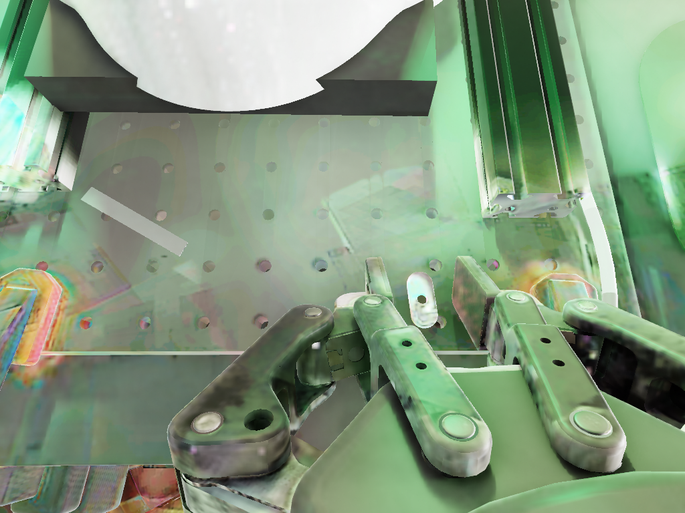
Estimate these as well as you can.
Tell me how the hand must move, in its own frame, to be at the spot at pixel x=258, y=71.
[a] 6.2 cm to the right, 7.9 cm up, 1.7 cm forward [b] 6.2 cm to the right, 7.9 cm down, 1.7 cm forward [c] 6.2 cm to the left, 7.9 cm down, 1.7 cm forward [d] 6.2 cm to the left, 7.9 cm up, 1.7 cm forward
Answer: d
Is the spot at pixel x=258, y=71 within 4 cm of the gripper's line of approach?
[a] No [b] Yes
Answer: a
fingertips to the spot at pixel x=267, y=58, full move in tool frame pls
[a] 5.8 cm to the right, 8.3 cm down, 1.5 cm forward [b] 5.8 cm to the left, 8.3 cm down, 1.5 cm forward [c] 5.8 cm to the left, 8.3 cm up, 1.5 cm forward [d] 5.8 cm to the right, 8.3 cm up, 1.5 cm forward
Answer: c
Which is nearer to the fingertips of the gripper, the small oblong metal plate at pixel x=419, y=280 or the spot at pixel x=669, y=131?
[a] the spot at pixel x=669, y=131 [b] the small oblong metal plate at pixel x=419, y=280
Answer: b
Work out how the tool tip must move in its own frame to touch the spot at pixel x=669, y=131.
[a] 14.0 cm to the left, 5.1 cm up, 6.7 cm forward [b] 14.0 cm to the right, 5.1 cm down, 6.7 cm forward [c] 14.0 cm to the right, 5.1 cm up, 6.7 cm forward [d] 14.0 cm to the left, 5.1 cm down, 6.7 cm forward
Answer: c
